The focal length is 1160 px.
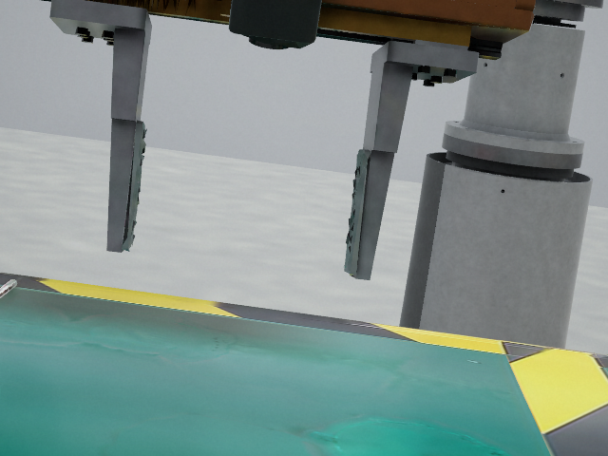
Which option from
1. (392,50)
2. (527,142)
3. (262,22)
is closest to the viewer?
(262,22)

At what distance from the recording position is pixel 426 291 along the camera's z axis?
1.103 m

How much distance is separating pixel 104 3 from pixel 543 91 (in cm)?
78.2

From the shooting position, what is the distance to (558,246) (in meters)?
1.071

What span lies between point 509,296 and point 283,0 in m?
0.794

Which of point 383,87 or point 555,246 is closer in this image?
point 383,87

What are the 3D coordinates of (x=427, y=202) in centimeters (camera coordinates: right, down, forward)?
(11.9, -2.4, 110.6)

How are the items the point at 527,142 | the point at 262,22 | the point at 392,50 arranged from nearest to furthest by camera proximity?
the point at 262,22 < the point at 392,50 < the point at 527,142

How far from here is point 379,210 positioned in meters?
0.355

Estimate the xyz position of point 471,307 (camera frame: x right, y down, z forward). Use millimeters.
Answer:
(156, 74, 1073)

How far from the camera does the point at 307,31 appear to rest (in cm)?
31.2

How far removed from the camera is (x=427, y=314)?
1101mm

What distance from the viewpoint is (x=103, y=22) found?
33.5cm

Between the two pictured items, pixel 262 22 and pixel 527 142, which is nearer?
pixel 262 22

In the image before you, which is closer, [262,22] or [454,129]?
[262,22]

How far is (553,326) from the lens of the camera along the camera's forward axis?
43.01 inches

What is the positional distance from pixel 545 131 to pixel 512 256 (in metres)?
0.122

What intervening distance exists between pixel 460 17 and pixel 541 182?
72.8 cm

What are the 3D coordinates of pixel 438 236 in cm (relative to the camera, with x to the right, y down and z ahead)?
(12.7, 0.8, 108.9)

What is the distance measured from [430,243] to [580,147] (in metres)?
0.167

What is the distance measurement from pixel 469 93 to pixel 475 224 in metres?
0.133

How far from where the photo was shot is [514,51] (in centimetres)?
106.0

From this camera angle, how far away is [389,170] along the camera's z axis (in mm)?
355
